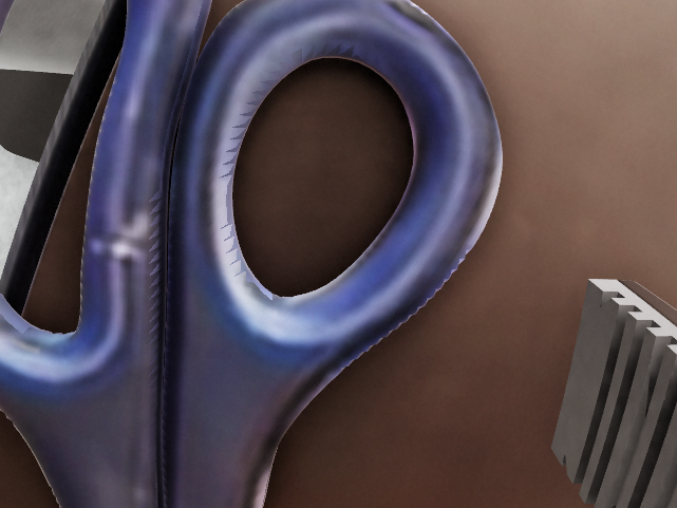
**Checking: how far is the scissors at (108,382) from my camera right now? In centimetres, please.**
roughly 8 cm

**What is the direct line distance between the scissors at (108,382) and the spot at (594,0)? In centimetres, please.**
roughly 9 cm

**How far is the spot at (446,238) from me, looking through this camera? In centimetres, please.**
roughly 8 cm

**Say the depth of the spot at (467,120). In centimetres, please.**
roughly 8 cm

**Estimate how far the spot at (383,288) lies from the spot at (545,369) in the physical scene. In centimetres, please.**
roughly 4 cm

